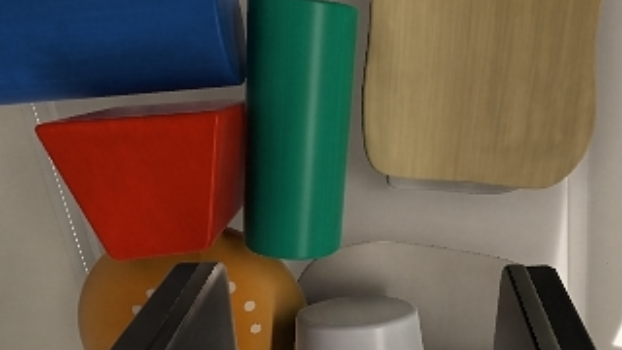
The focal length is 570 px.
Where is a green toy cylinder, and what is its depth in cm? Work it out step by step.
Location: (286, 131)
Endpoints: (245, 125), (349, 128)
Apparent size = √((349 − 245)² + (128 − 125)²) = 104 px
Actual size ≈ 2.6 cm
Distance from the camera = focal length × actual size / apparent size = 570 × 2.6 / 104 = 14.2 cm
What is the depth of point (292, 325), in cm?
16.8
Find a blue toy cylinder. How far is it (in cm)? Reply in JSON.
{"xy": [175, 12], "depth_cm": 12.4}
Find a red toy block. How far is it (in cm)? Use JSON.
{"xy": [195, 185], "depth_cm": 12.6}
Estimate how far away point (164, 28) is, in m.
0.125
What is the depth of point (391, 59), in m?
0.148
